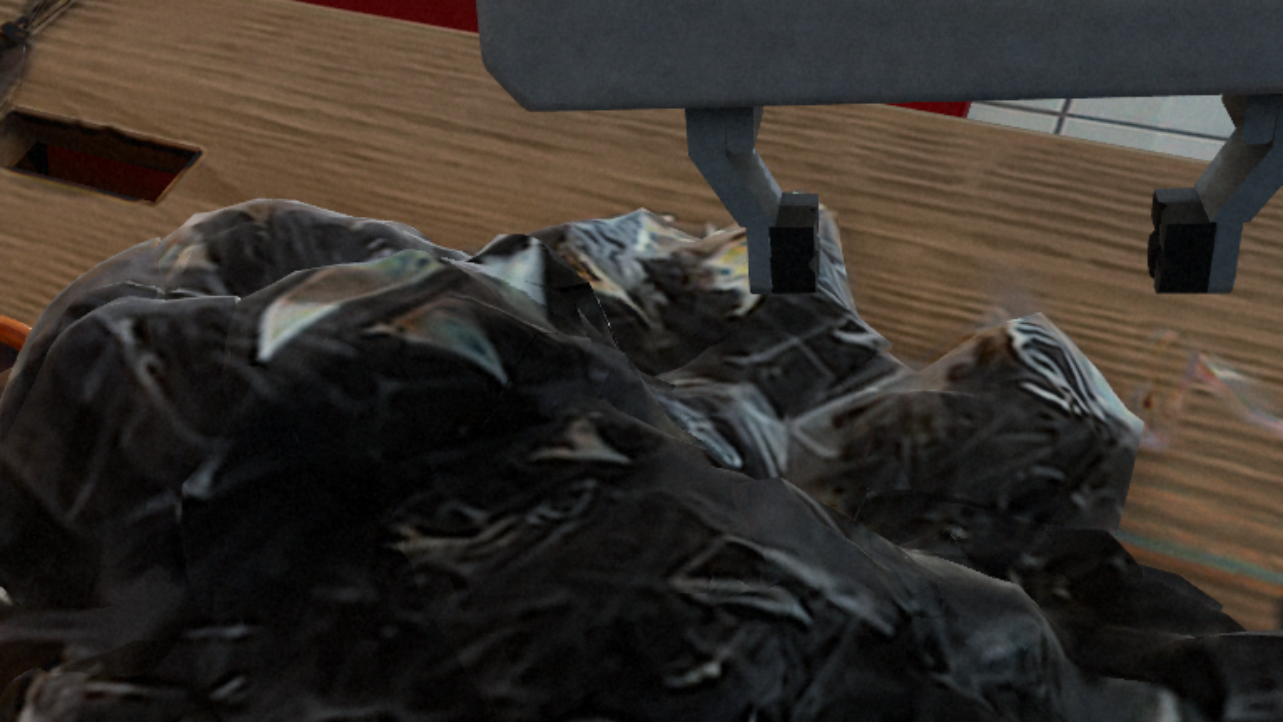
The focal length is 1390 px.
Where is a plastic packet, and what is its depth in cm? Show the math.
Location: (988, 405)
Edge pixels: (853, 388), (1140, 435)
Size in pixels = √((1140 − 853)² + (435 − 388)²) = 291 px
Physical size ≈ 6.9 cm
Distance = focal length × physical size ÷ size in pixels = 1390 × 6.9 ÷ 291 = 33.0 cm
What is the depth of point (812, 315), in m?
0.354
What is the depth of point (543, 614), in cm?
21.7
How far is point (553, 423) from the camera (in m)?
0.266
